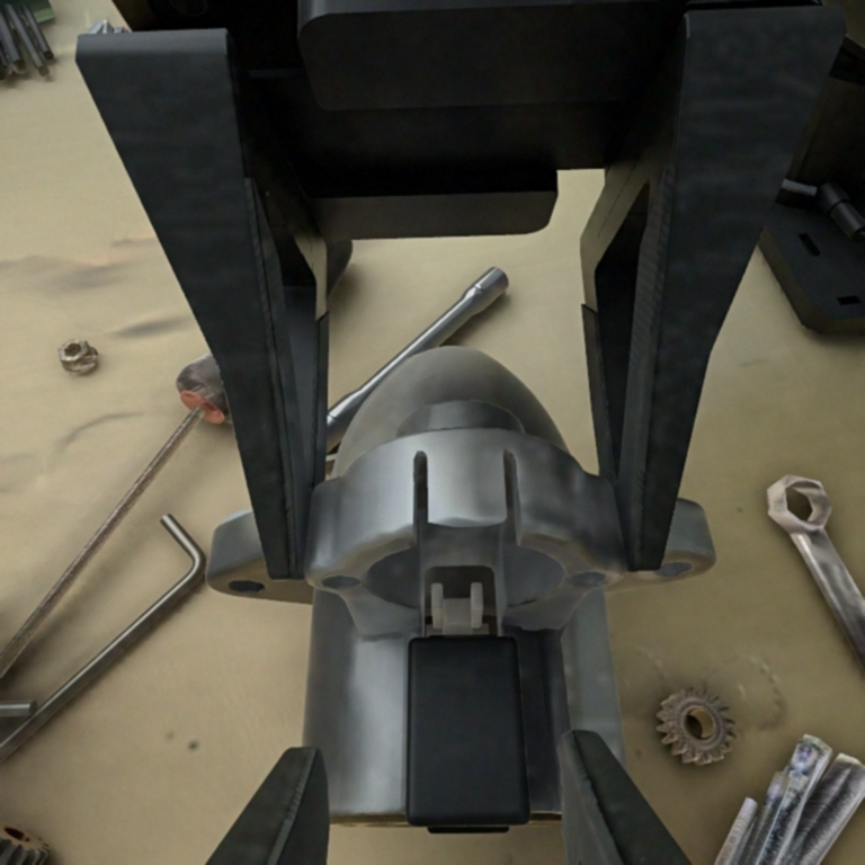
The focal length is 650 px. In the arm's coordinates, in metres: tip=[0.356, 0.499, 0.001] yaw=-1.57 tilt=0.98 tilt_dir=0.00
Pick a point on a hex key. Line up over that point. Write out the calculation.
Hex key: at (91, 666)
Where the gripper would land: (442, 775)
Offset right in the image: about -0.114 m
Offset up in the image: about 0.040 m
Image right, in the arm's axes = (cos(yaw), sin(yaw)) = (cos(-1.57), sin(-1.57)) = (0.001, -1.000)
Image up, in the arm's axes = (-sin(yaw), cos(yaw)) = (1.000, 0.001)
Move = offset right * image right + offset up * image up = -0.114 * (0.001, -1.000) + 0.040 * (1.000, 0.001) = (0.040, 0.114) m
Target = tip + move = (0.356, 0.499) + (0.040, 0.114) = (0.396, 0.613) m
Length of the move = sqrt(0.040^2 + 0.114^2) = 0.121 m
Lined up before moving (within 0.02 m)? 0.121 >= 0.02, so no
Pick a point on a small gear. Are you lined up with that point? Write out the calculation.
Small gear: at (680, 712)
Where the gripper would land: (442, 775)
Offset right in the image: about 0.074 m
Offset up in the image: about 0.021 m
Image right, in the arm's axes = (cos(yaw), sin(yaw)) = (cos(-1.57), sin(-1.57)) = (0.001, -1.000)
Image up, in the arm's axes = (-sin(yaw), cos(yaw)) = (1.000, 0.001)
Move = offset right * image right + offset up * image up = 0.074 * (0.001, -1.000) + 0.021 * (1.000, 0.001) = (0.021, -0.074) m
Target = tip + move = (0.356, 0.499) + (0.021, -0.074) = (0.377, 0.425) m
Length of the move = sqrt(0.021^2 + (-0.074)^2) = 0.077 m
Lined up (within 0.02 m)? 0.077 >= 0.02, so no
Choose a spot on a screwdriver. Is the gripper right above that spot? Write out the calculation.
Screwdriver: at (204, 376)
Where the gripper would land: (442, 775)
Offset right in the image: about -0.086 m
Offset up in the image: about 0.141 m
Image right, in the arm's axes = (cos(yaw), sin(yaw)) = (cos(-1.57), sin(-1.57)) = (0.001, -1.000)
Image up, in the arm's axes = (-sin(yaw), cos(yaw)) = (1.000, 0.001)
Move = offset right * image right + offset up * image up = -0.086 * (0.001, -1.000) + 0.141 * (1.000, 0.001) = (0.141, 0.086) m
Target = tip + move = (0.356, 0.499) + (0.141, 0.086) = (0.497, 0.585) m
Length of the move = sqrt(0.141^2 + 0.086^2) = 0.165 m
Lined up (within 0.02 m)? 0.165 >= 0.02, so no
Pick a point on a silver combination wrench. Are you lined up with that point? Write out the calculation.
Silver combination wrench: at (829, 570)
Where the gripper would land: (442, 775)
Offset right in the image: about 0.137 m
Offset up in the image: about 0.066 m
Image right, in the arm's axes = (cos(yaw), sin(yaw)) = (cos(-1.57), sin(-1.57)) = (0.001, -1.000)
Image up, in the arm's axes = (-sin(yaw), cos(yaw)) = (1.000, 0.001)
Move = offset right * image right + offset up * image up = 0.137 * (0.001, -1.000) + 0.066 * (1.000, 0.001) = (0.066, -0.137) m
Target = tip + move = (0.356, 0.499) + (0.066, -0.137) = (0.422, 0.362) m
Length of the move = sqrt(0.066^2 + (-0.137)^2) = 0.152 m
Lined up (within 0.02 m)? 0.152 >= 0.02, so no
